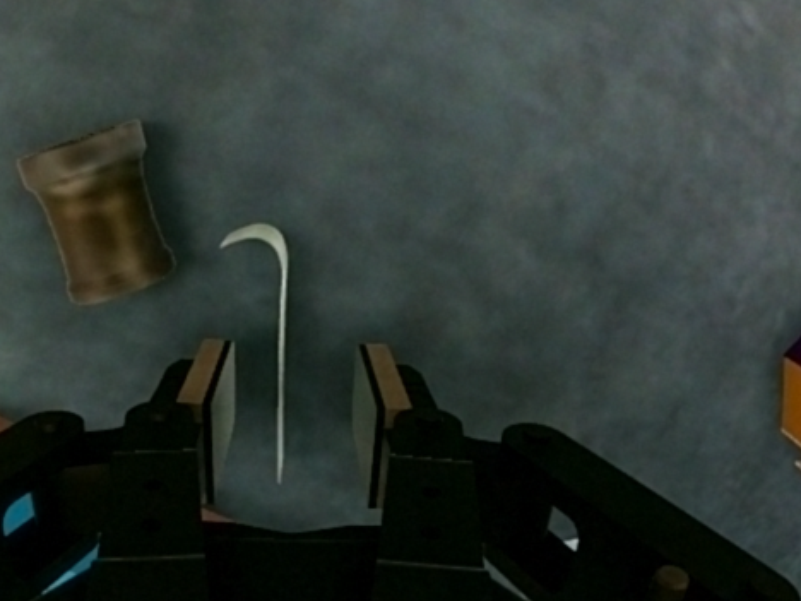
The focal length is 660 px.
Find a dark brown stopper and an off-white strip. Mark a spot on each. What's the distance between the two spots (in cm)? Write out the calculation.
Dark brown stopper: at (96, 226), depth ~ 13.3 cm
Off-white strip: at (267, 233), depth ~ 15.0 cm
Offset in the image plane ~ 3.5 cm
Depth offset = 15.0 - 13.3 = 1.7 cm
Straight-line distance = sqrt(offset in the image plane**2 + depth offset**2) = sqrt(3.5**2 + 1.7**2) = 3.9 cm
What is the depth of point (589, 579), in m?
0.09
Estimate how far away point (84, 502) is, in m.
0.11
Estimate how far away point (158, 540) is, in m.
0.07
